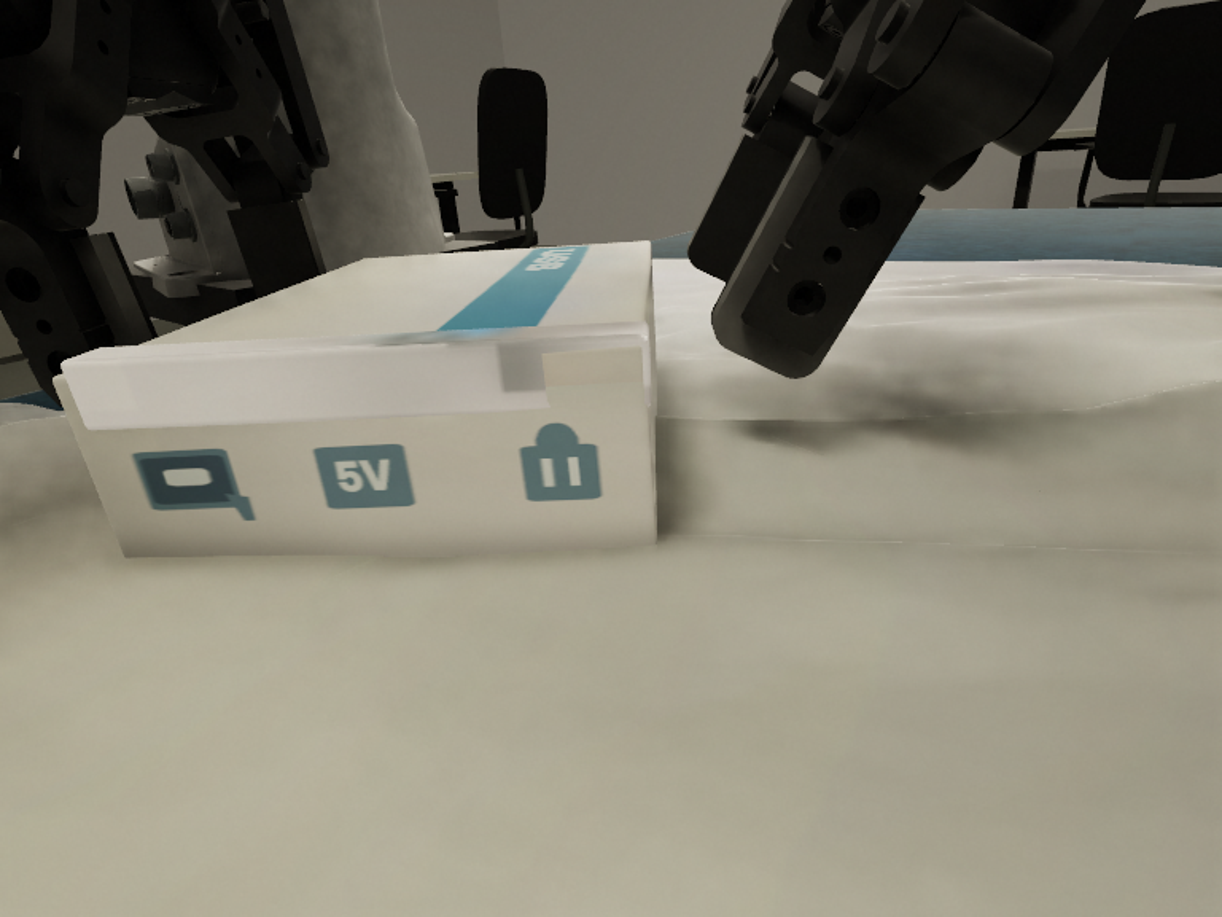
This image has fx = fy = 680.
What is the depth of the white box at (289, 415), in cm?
11.1
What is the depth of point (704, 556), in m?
0.111
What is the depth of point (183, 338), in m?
0.131
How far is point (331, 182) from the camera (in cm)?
35.6
